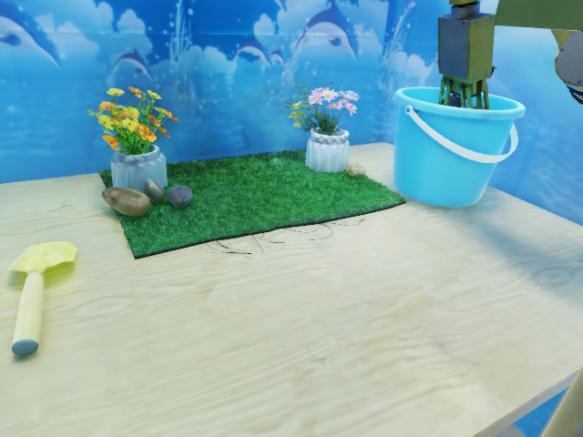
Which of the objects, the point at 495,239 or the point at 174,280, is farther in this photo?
the point at 495,239

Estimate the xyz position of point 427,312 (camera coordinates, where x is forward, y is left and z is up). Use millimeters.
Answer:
(444, -156, -108)

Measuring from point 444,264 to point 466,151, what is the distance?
0.661ft

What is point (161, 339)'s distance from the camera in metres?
0.39

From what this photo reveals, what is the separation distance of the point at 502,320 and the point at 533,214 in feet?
1.14

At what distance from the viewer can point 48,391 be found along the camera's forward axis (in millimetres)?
326

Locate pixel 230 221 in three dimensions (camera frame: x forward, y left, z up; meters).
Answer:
(0.597, 0.094, -0.005)

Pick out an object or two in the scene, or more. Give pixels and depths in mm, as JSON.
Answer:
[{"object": "green artificial grass mat", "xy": [228, 197], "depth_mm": 676}, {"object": "round grey pebble", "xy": [156, 192], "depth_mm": 622}, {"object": "long tan pebble", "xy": [115, 196], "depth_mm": 582}, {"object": "yellow shovel", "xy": [25, 317], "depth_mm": 368}, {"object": "white pot", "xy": [149, 161], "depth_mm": 650}, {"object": "purplish grey pebble", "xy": [176, 197], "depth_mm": 617}]

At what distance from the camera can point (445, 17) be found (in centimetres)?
63.0

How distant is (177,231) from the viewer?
561 mm

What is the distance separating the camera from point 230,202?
653mm

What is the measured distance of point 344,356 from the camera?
380 mm

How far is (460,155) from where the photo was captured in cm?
62.8

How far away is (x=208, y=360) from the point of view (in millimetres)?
366

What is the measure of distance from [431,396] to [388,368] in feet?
0.14

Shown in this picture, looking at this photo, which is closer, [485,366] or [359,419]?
[359,419]

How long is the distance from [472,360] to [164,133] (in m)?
0.59
